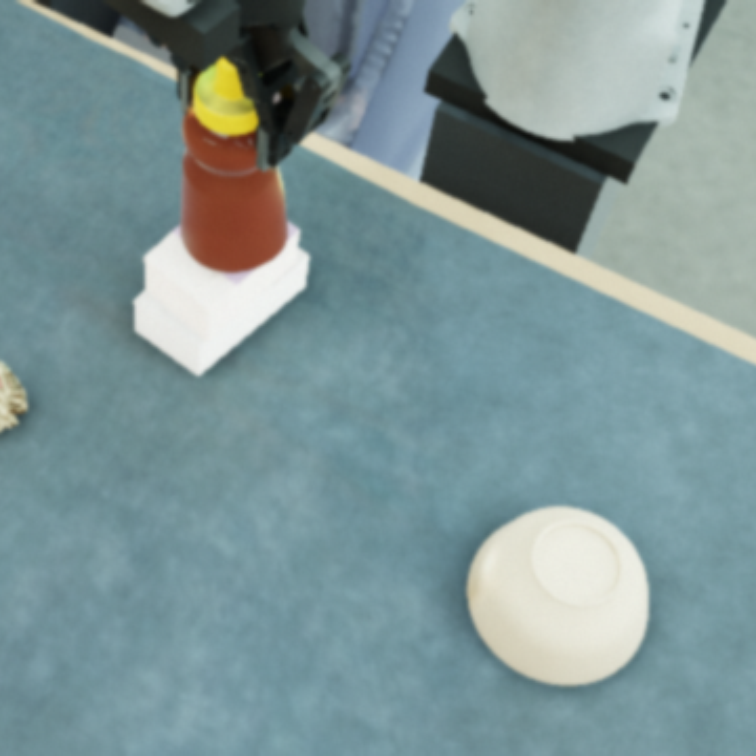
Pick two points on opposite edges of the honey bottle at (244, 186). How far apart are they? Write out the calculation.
Real size ≈ 6.2 cm
Edges: (181, 186), (282, 186)
Apparent size = 282 - 181 = 101 px
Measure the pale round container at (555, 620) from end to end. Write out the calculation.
Real size ≈ 10.8 cm
Edges: (468, 595), (648, 595)
Apparent size = 648 - 468 = 180 px
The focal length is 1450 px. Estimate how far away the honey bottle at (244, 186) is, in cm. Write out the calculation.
Distance from the camera = focal length × real size / apparent size = 1450 × 6.2 / 101 = 89.0 cm
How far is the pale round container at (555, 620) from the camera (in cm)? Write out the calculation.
Distance from the camera = focal length × real size / apparent size = 1450 × 10.8 / 180 = 87.0 cm
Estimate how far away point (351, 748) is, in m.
0.851
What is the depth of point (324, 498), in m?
0.933
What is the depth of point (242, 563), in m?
0.907
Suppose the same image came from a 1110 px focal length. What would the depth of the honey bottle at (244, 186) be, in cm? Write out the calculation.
Distance from the camera = focal length × real size / apparent size = 1110 × 6.2 / 101 = 68.1 cm
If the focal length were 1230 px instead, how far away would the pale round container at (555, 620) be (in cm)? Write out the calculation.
Distance from the camera = focal length × real size / apparent size = 1230 × 10.8 / 180 = 73.8 cm
